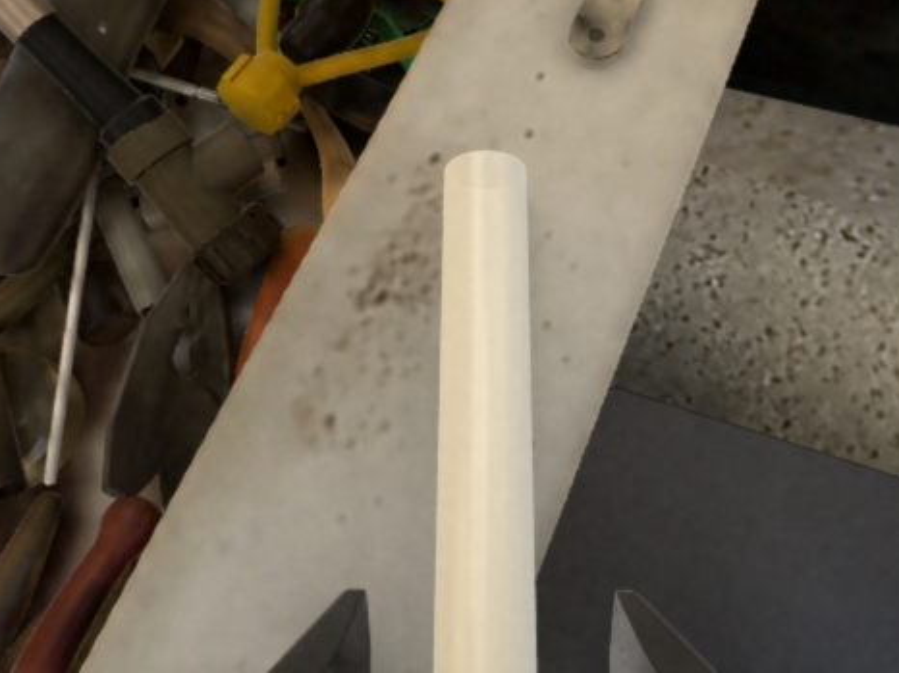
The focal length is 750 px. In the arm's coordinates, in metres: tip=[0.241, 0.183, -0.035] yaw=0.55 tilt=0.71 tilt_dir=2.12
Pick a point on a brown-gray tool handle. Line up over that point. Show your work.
Brown-gray tool handle: at (8, 608)
Where the gripper would land: (489, 620)
Offset right in the picture ≈ -0.165 m
Offset up in the picture ≈ -0.005 m
Picture right, in the arm's axes = (cos(yaw), sin(yaw)) = (cos(0.55), sin(0.55)) = (0.853, 0.523)
Picture up, in the arm's axes = (-sin(yaw), cos(yaw)) = (-0.523, 0.853)
Move = offset right * picture right + offset up * picture up = -0.165 * (0.853, 0.523) + (-0.005) * (-0.523, 0.853) = (-0.138, -0.091) m
Goal = tip + move = (0.241, 0.183) + (-0.138, -0.091) = (0.103, 0.092) m
Length of the move = sqrt((-0.138)^2 + (-0.091)^2) = 0.165 m
Lined up already (within 0.02 m)? 0.165 >= 0.02, so no
